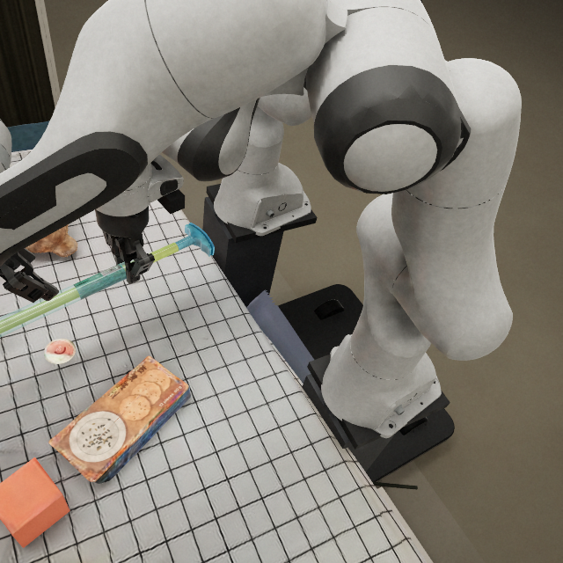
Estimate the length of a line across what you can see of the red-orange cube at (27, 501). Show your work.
Actual size ~ 9.4 cm
Edges: (8, 476), (48, 528)
Size in the image = sqrt((48 - 8)**2 + (528 - 476)**2) = 66 px
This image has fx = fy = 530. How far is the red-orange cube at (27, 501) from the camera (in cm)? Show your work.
Distance from the camera = focal length * actual size / size in the image = 530 * 9.4 / 66 = 75.5 cm
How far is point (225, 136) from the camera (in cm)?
66.1
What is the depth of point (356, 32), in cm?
38.2
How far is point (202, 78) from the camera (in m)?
0.374
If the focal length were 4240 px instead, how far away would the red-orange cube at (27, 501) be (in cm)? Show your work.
Distance from the camera = focal length * actual size / size in the image = 4240 * 9.4 / 66 = 603.9 cm
